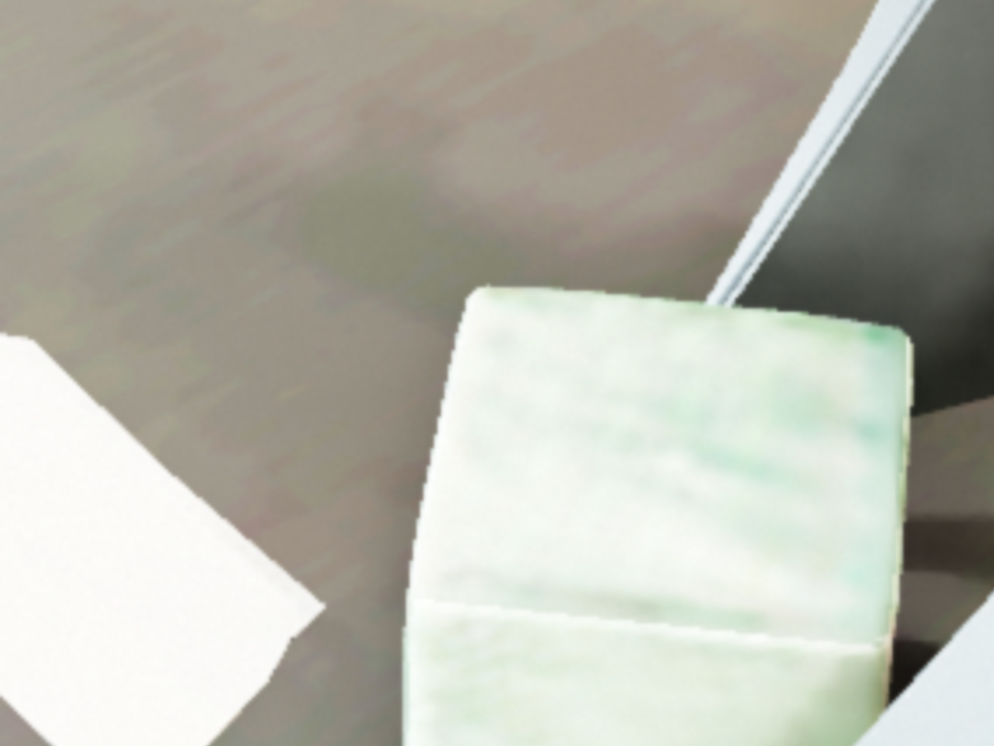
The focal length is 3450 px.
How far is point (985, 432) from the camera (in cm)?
26.2
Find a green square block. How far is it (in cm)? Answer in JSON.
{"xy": [624, 726], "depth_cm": 21.2}
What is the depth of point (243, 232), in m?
0.27
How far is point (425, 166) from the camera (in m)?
0.28
